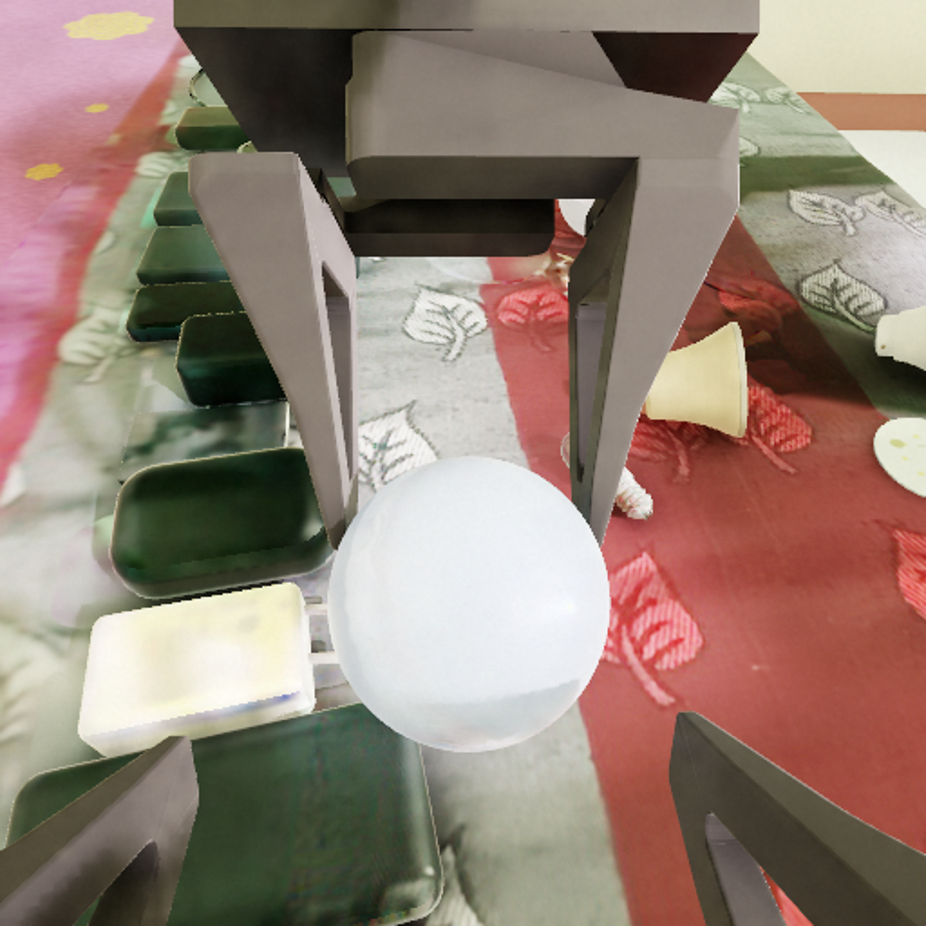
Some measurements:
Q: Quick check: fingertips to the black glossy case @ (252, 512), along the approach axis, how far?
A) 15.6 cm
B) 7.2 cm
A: A)
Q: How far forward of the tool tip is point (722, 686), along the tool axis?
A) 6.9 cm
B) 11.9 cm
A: B)
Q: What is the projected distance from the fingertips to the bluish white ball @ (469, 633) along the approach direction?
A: 1.1 cm
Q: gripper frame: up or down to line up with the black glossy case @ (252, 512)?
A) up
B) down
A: B)
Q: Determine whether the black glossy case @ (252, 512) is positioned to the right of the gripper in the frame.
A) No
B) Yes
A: A)
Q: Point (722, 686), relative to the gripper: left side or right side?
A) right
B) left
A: A)
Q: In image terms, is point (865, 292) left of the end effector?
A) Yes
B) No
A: B)
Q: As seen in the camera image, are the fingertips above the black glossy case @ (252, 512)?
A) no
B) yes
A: A)
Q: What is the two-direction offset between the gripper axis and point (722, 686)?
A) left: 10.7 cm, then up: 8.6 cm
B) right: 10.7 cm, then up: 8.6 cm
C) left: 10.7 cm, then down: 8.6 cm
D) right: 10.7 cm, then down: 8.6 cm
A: D)
